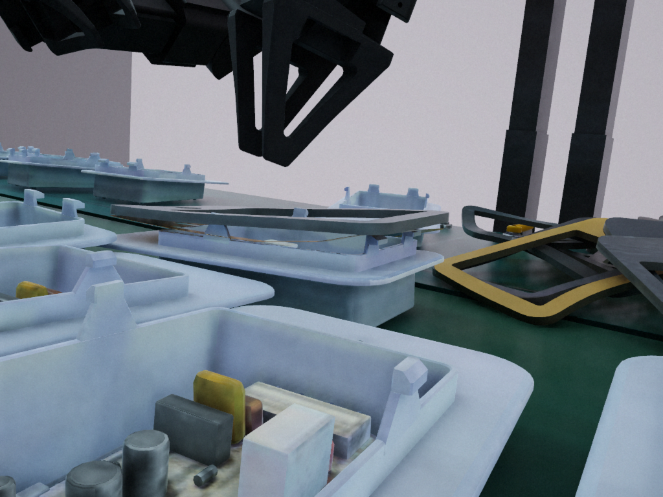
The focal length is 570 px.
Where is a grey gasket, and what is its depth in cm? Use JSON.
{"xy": [395, 217], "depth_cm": 26.5}
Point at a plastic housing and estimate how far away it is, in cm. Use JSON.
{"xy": [68, 175], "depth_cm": 70.4}
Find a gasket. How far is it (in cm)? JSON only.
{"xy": [471, 223], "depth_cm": 53.6}
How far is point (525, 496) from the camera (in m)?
0.145
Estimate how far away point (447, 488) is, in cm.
9.6
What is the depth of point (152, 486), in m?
0.108
